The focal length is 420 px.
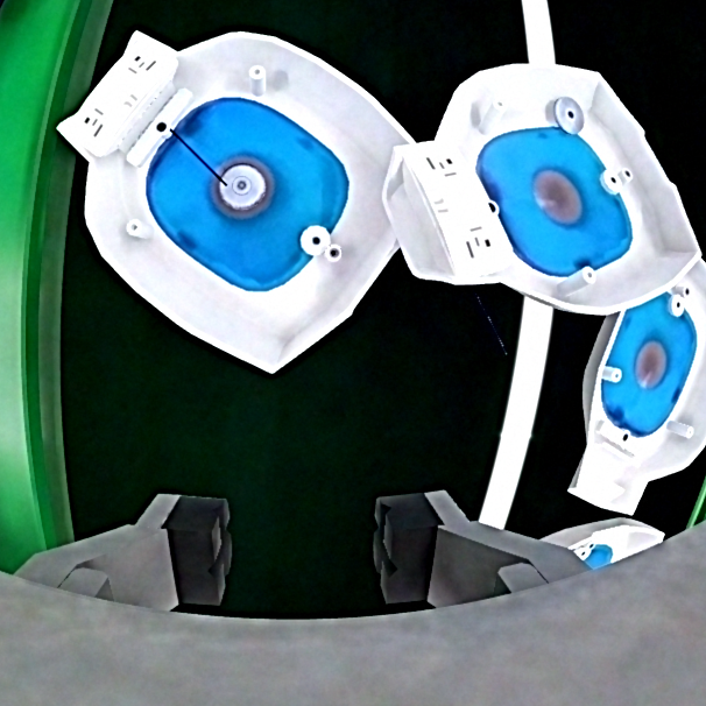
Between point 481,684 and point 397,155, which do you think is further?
point 397,155

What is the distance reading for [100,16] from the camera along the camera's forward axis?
4.35 inches

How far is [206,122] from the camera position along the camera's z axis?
0.122 metres

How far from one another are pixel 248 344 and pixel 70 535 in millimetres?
133

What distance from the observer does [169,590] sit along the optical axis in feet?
0.216

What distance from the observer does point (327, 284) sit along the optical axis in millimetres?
141

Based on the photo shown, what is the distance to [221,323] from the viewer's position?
0.424 feet

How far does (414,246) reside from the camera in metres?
0.118

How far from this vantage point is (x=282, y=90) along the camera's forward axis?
0.123 metres

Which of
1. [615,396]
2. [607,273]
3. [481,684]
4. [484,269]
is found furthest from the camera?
[615,396]

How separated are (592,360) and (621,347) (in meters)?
0.025

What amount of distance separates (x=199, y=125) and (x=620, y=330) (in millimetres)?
186

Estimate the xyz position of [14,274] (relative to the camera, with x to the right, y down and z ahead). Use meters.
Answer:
(-0.124, -0.025, 0.119)

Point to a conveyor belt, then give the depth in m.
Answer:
(57, 478), 0.147 m

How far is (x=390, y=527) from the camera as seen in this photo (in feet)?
0.239

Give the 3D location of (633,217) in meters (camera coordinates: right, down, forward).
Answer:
(0.113, -0.048, 0.138)

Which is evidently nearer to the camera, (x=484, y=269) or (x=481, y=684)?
(x=481, y=684)

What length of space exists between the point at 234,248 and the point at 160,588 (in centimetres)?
10.5
